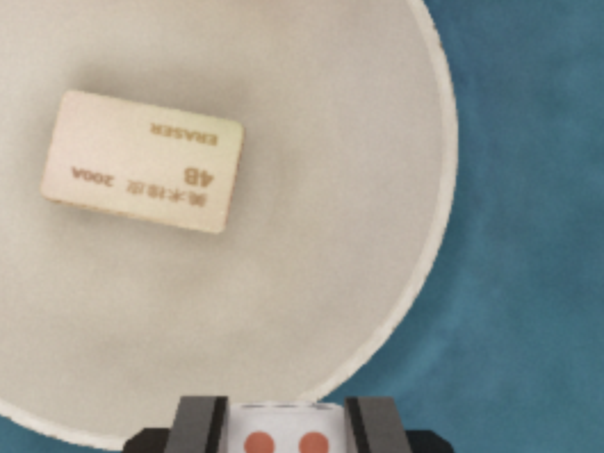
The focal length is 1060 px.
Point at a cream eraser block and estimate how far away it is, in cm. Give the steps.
Pixel: (190, 165)
Edge pixels: (50, 144), (236, 179)
Span in the image = sqrt((236 - 50)^2 + (179 - 144)^2) = 189 px
Real span ≈ 4.2 cm
Depth = focal length * real span / span in the image = 1060 * 4.2 / 189 = 23.6 cm
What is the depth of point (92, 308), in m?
0.243
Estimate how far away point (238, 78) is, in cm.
25.0
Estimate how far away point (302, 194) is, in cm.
24.6
